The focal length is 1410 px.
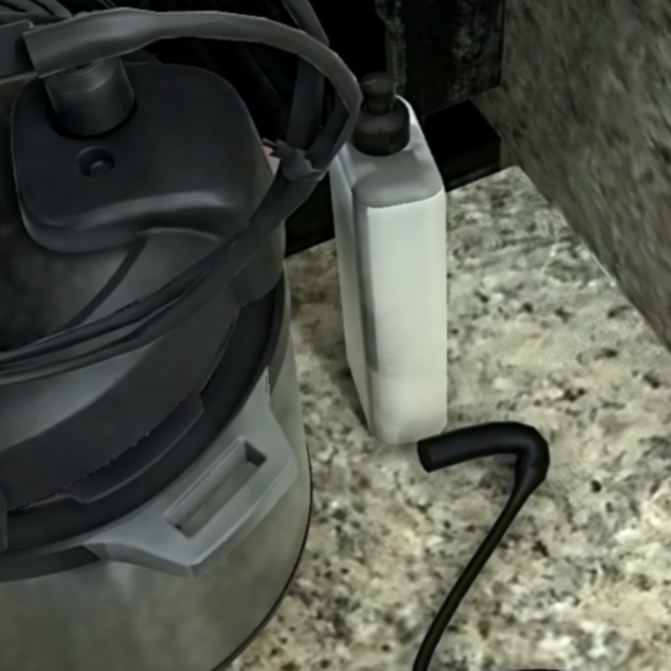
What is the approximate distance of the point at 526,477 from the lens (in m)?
0.685

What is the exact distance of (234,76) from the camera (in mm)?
809

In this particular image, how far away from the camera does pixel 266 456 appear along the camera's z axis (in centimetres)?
49.9

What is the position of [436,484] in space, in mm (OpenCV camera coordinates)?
(50, 75, 708)

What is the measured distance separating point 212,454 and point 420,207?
0.503ft

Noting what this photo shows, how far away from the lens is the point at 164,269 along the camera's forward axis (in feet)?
1.544

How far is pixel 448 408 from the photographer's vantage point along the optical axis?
0.736 m

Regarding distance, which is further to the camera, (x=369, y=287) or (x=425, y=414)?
(x=425, y=414)

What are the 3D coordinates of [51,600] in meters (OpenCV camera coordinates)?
(-0.103, 0.096, 0.503)

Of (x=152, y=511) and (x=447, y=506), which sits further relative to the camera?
(x=447, y=506)

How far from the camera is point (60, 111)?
0.482 m

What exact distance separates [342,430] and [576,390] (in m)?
0.123

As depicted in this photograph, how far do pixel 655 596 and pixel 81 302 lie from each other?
336 mm

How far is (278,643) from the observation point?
65.9 centimetres

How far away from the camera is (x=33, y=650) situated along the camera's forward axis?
0.531 m

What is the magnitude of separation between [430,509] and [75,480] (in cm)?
26.9
